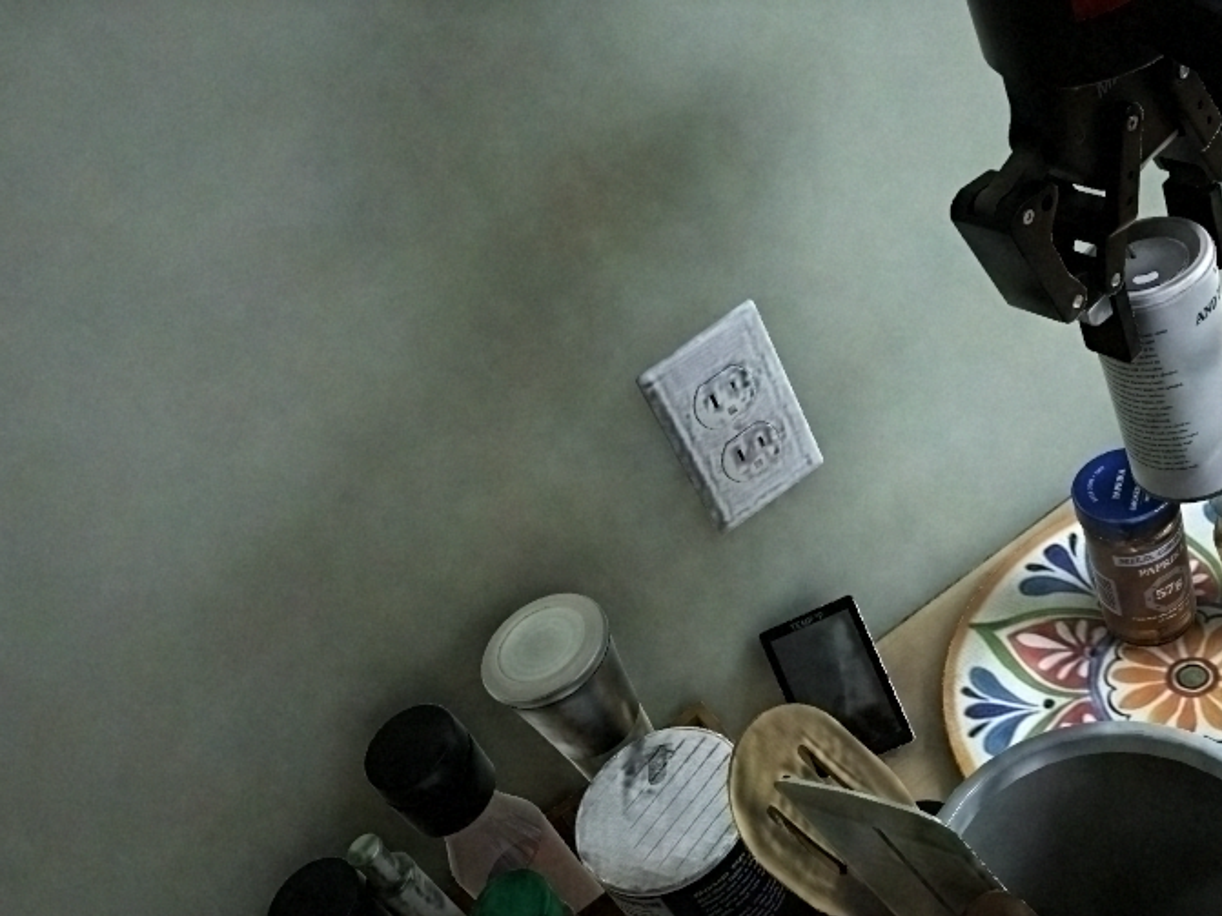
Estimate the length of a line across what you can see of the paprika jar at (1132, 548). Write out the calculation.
Real span ≈ 4.9 cm
Opposite edges: (1089, 560), (1185, 534)
Span in the image = √((1185 − 1089)² + (560 − 534)²) = 99 px
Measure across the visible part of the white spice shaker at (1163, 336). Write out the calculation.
Real span ≈ 12.0 cm
Opposite edges: (1140, 218), (1196, 502)
Span in the image = √((1196 − 1140)² + (502 − 218)²) = 289 px
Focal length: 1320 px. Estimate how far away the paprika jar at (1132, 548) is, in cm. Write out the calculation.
Distance from the camera = focal length × real span ÷ span in the image = 1320 × 4.9 ÷ 99 = 65.3 cm
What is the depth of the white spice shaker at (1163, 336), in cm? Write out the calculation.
Distance from the camera = focal length × real span ÷ span in the image = 1320 × 12.0 ÷ 289 = 54.8 cm
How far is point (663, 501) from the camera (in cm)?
68.3
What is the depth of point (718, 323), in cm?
64.2
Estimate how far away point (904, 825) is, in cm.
37.7
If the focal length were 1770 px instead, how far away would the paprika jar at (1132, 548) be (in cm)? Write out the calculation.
Distance from the camera = focal length × real span ÷ span in the image = 1770 × 4.9 ÷ 99 = 87.6 cm
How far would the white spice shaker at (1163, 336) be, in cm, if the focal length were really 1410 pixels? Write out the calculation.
Distance from the camera = focal length × real span ÷ span in the image = 1410 × 12.0 ÷ 289 = 58.5 cm
